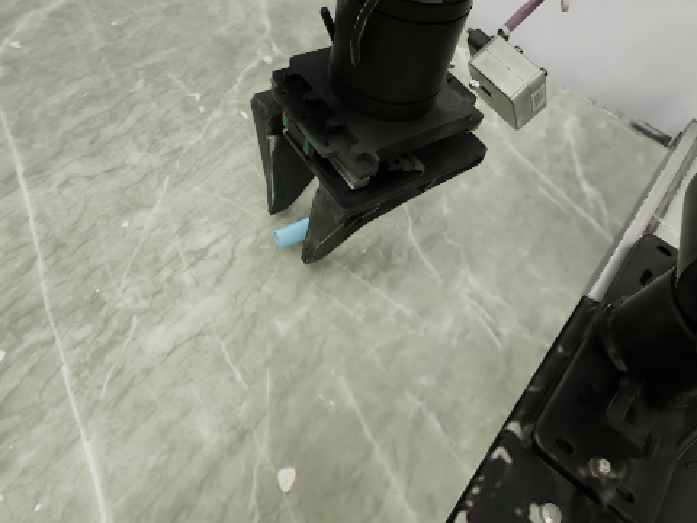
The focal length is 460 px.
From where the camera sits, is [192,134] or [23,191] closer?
[23,191]

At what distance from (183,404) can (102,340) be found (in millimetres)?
58

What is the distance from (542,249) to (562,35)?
295 mm

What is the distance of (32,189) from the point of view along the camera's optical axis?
29.8cm

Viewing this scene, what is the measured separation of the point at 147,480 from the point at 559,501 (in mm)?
206

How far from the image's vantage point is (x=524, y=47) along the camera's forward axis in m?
0.524

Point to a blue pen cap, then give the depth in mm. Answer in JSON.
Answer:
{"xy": [296, 230], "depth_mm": 297}

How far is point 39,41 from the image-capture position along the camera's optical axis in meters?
0.376

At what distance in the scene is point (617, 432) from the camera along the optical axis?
25.2 cm

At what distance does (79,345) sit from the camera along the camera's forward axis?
0.817 feet

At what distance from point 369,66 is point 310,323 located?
146 mm

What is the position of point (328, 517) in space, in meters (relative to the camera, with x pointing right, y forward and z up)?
(-0.009, 0.222, -0.123)

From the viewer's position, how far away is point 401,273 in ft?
0.999

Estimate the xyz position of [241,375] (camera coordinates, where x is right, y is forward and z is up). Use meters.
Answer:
(-0.058, 0.253, -0.062)

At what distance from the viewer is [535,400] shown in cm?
26.7

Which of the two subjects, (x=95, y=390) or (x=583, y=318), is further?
(x=583, y=318)

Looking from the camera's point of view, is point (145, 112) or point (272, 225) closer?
point (272, 225)

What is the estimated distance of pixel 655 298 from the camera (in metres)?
0.246
